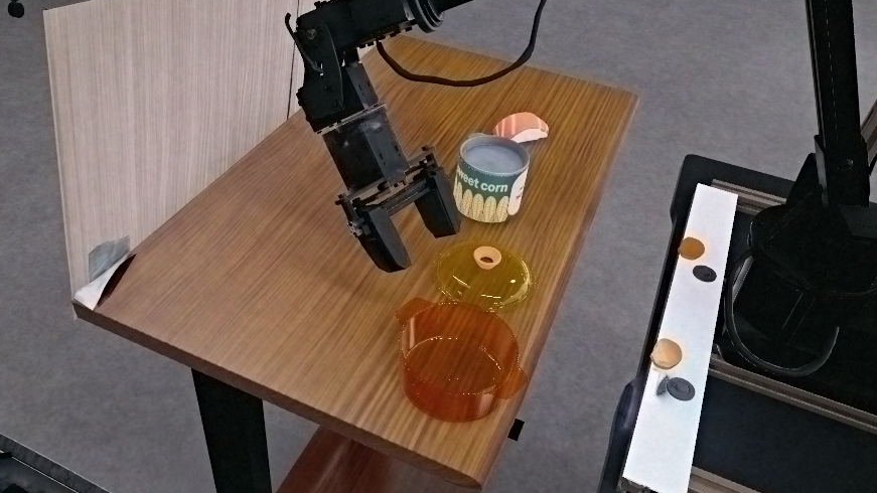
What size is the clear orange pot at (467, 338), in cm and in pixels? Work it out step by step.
Actual size: about 8.9 cm
Edges: (458, 301), (466, 422)
Size in the image = sqrt((466 - 458)^2 + (422 - 301)^2) = 121 px
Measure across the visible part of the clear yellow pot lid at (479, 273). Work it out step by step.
Actual size: about 8.8 cm
Edges: (435, 261), (534, 288)
Size in the image = sqrt((534 - 435)^2 + (288 - 261)^2) = 103 px
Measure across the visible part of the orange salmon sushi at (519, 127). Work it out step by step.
Actual size: about 5.9 cm
Edges: (493, 132), (545, 123)
Size in the image = sqrt((545 - 493)^2 + (132 - 123)^2) = 53 px
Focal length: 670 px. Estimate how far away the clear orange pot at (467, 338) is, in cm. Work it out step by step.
Depth = focal length * actual size / size in the image = 670 * 8.9 / 121 = 49.3 cm
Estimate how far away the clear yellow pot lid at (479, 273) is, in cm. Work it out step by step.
Depth = focal length * actual size / size in the image = 670 * 8.8 / 103 = 57.2 cm
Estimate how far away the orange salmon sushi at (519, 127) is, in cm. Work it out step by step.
Depth = focal length * actual size / size in the image = 670 * 5.9 / 53 = 74.6 cm
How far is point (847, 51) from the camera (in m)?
0.409
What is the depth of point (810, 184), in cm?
50.9
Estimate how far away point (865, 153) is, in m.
0.445
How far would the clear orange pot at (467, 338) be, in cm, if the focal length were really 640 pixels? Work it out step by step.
Depth = focal length * actual size / size in the image = 640 * 8.9 / 121 = 47.1 cm
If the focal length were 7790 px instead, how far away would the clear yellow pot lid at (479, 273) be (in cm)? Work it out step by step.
Depth = focal length * actual size / size in the image = 7790 * 8.8 / 103 = 665.6 cm
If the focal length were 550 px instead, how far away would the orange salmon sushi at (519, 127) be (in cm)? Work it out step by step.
Depth = focal length * actual size / size in the image = 550 * 5.9 / 53 = 61.2 cm
